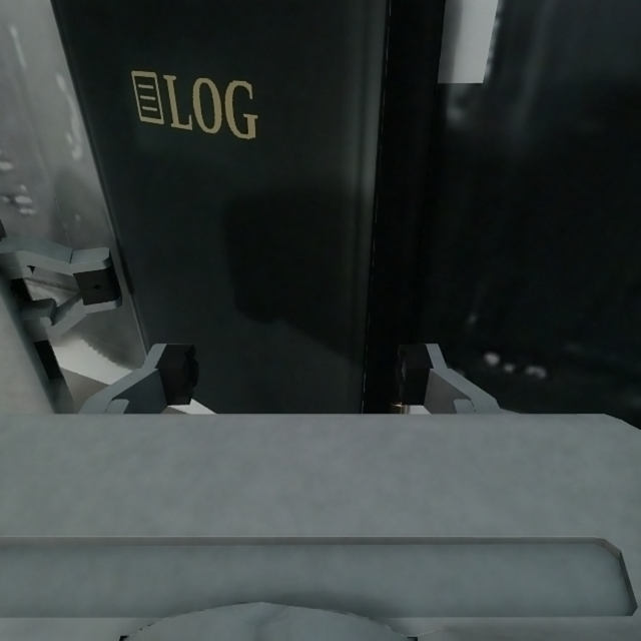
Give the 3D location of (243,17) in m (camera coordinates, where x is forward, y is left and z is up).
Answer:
(0.133, 0.023, 0.089)

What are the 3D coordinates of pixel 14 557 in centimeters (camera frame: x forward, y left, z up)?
(9.5, 6.5, -5.0)

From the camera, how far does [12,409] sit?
24.5 centimetres

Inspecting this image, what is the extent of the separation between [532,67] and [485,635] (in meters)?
0.146

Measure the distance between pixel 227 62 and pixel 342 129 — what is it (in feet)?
0.151

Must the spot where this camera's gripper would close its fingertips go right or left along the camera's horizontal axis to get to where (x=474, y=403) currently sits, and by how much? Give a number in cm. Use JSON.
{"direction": "right", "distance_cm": 5.8}

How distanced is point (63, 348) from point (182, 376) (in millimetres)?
234

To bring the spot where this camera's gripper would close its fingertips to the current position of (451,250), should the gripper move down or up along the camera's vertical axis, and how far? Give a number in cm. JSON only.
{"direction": "up", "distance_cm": 4.1}

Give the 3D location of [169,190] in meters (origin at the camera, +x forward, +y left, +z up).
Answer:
(0.191, 0.064, 0.055)

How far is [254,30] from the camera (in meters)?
0.133

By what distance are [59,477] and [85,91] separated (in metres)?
0.167

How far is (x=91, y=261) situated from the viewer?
0.228 metres

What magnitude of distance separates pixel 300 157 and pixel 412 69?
0.150 ft

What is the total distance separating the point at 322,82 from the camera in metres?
0.128

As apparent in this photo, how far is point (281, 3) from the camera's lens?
0.124m

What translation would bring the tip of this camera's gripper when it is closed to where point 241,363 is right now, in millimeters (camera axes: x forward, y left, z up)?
(38, 29, -7)

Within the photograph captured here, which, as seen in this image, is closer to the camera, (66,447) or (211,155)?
(66,447)

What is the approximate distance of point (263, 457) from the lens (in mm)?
114

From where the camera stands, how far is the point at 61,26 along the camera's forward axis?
186 millimetres

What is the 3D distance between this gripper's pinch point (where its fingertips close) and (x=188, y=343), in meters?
0.086

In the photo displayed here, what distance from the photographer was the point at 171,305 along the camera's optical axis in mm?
233

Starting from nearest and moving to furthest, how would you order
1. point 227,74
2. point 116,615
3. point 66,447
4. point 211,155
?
1. point 116,615
2. point 66,447
3. point 227,74
4. point 211,155

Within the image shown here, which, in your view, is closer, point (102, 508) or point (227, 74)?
point (102, 508)

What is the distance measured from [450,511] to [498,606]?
0.020 metres

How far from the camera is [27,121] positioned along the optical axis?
238 mm

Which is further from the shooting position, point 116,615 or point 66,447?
point 66,447

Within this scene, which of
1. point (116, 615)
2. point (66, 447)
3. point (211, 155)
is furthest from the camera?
point (211, 155)
